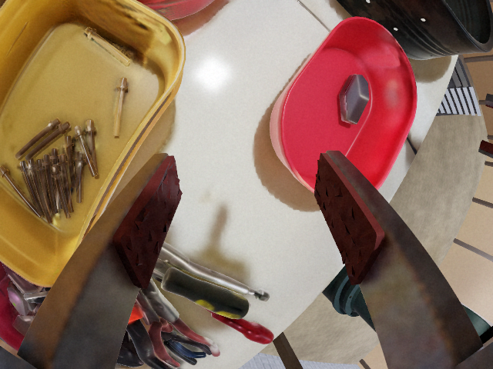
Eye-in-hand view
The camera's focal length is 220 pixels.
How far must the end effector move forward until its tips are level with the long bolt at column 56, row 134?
2.9 inches forward.

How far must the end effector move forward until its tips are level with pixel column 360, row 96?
7.0 inches forward.

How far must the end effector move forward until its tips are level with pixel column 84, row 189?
2.8 inches forward.

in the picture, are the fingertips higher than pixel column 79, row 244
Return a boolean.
True.

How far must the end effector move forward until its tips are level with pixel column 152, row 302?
2.1 inches forward.

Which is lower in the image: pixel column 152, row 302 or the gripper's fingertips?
Pixel column 152, row 302.

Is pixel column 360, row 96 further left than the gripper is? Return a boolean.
False

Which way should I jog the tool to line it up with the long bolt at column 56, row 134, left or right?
Left.

